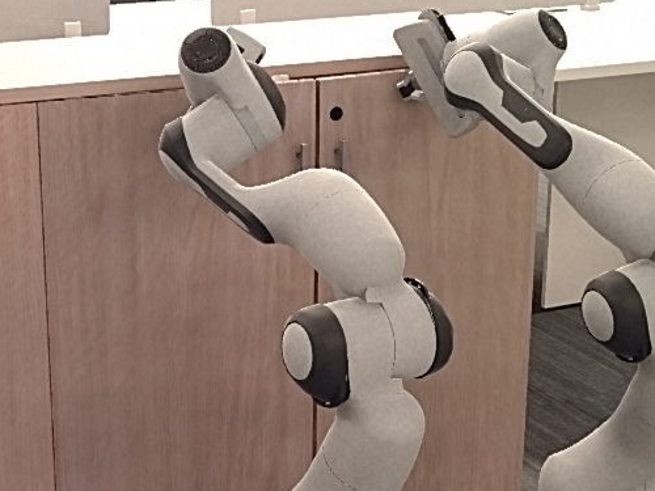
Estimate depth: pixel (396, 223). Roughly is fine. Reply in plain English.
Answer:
I'd estimate 2.4 m.
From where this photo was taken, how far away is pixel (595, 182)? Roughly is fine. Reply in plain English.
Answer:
Close to 1.9 m.
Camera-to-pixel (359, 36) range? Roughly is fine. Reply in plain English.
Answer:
I'd estimate 2.5 m.
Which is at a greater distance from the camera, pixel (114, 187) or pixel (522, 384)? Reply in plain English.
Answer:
Pixel (522, 384), it's more distant.
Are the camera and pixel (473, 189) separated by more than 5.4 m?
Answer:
Nope.
